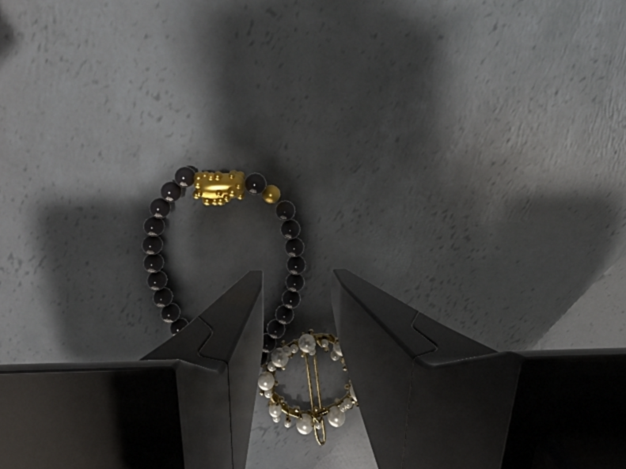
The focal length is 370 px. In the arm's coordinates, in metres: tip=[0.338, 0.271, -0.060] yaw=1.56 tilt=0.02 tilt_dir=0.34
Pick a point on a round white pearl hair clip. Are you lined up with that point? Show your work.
Round white pearl hair clip: pixel (335, 418)
Spot straight below the gripper: (295, 273)
Offset right in the image ≈ 0.015 m
Offset up in the image ≈ -0.059 m
Image right, in the arm's axes = (cos(yaw), sin(yaw)) = (cos(1.56), sin(1.56)) = (0.011, 1.000)
Image up, in the arm's axes = (-sin(yaw), cos(yaw)) = (-1.000, 0.011)
Move = offset right * image right + offset up * image up = 0.015 * (0.011, 1.000) + (-0.059) * (-1.000, 0.011) = (0.059, 0.014) m
Target = tip + move = (0.338, 0.271) + (0.059, 0.014) = (0.397, 0.285) m
Distance to move = sqrt(0.059^2 + 0.014^2) = 0.061 m
Lined up (within 0.02 m)? 0.061 >= 0.02, so no
